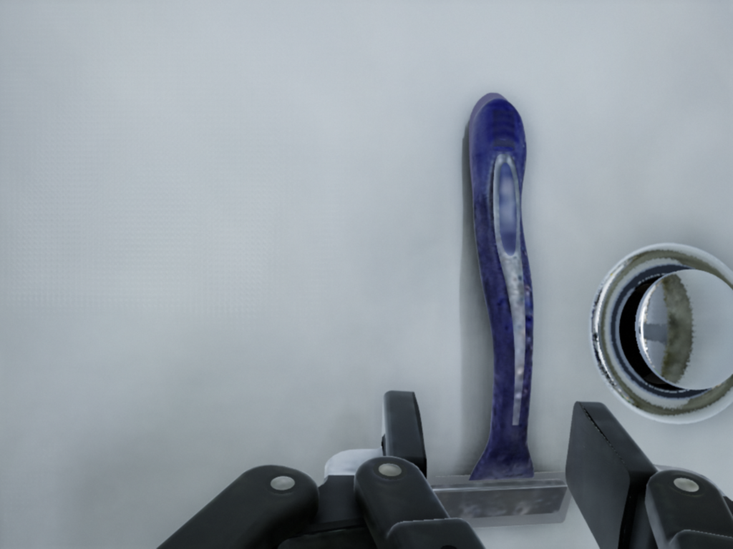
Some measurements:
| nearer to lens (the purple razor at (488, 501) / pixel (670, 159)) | the purple razor at (488, 501) |
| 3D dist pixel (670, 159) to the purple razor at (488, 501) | 12 cm |
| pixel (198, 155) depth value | 20 cm |
